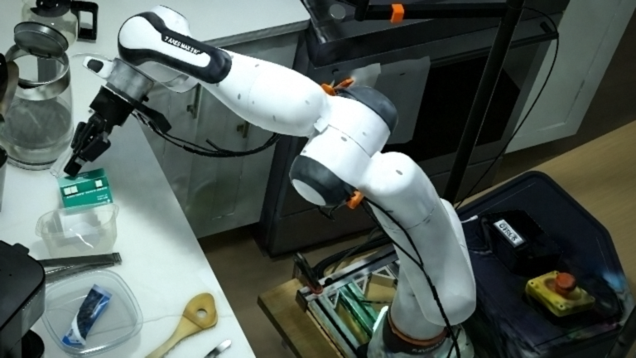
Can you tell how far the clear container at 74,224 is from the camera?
231 centimetres.
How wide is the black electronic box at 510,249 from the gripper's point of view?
11 centimetres.
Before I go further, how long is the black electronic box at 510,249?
16 centimetres.
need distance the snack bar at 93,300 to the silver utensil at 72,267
10 centimetres.
